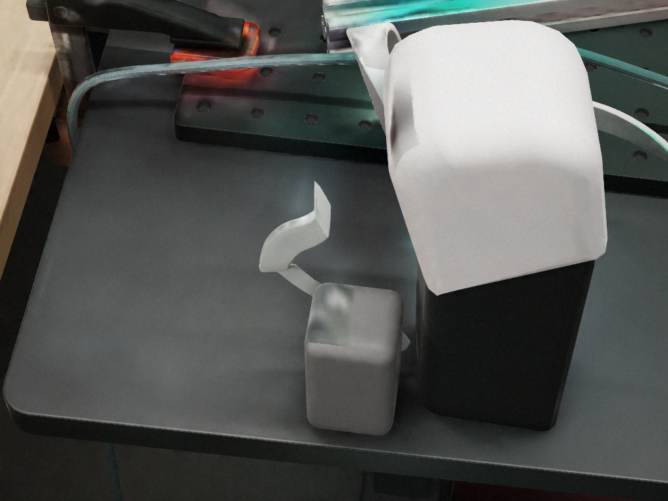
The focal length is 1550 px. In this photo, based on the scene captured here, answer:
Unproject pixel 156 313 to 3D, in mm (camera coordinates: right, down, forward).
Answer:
(-77, 27, 675)

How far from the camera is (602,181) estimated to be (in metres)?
0.50

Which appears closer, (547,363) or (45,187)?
(547,363)

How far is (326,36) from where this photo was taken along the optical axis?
0.73 metres

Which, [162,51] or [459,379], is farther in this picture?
[162,51]

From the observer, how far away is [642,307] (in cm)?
67.7

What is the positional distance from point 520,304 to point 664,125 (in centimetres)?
19.4

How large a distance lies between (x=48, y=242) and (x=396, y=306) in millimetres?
183

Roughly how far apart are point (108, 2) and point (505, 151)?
11.66 inches

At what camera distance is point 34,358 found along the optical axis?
66.2 cm

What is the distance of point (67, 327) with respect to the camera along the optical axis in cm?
67.1

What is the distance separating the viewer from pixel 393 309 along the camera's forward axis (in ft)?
1.96

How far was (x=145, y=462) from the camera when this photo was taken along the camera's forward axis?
4.764 feet

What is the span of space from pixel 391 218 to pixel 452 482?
30.61 inches

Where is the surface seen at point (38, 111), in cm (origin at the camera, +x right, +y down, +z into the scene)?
(-14.4, -6.7, 75.1)

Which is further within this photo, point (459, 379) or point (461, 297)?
point (459, 379)

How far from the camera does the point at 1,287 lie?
5.110 ft

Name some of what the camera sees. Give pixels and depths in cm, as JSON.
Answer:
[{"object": "white rounded box", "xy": [480, 162], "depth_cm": 48.6}, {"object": "small grey block", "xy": [348, 353], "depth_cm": 58.8}]
